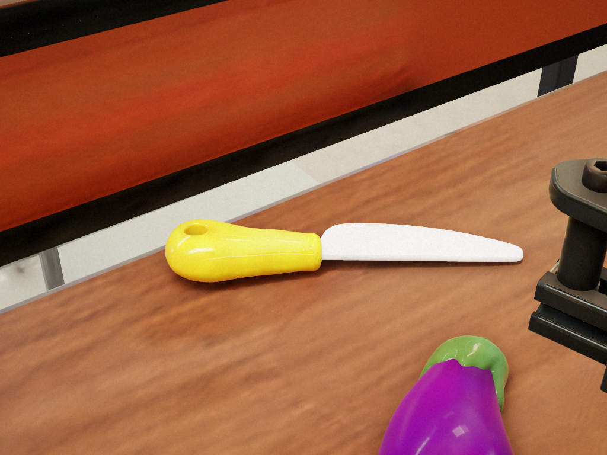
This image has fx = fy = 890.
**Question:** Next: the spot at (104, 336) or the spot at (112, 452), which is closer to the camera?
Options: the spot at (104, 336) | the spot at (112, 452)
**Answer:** the spot at (112, 452)

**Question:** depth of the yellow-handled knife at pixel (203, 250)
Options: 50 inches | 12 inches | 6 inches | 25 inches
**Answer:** 12 inches

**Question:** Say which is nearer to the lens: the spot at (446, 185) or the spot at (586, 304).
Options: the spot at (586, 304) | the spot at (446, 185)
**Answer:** the spot at (586, 304)

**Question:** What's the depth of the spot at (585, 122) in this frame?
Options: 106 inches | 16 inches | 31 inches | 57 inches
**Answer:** 16 inches

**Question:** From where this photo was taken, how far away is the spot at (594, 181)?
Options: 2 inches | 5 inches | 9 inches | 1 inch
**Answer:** 5 inches

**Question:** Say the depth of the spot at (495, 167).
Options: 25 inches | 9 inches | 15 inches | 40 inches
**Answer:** 15 inches

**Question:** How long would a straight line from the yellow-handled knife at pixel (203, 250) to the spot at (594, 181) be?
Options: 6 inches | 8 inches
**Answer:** 8 inches

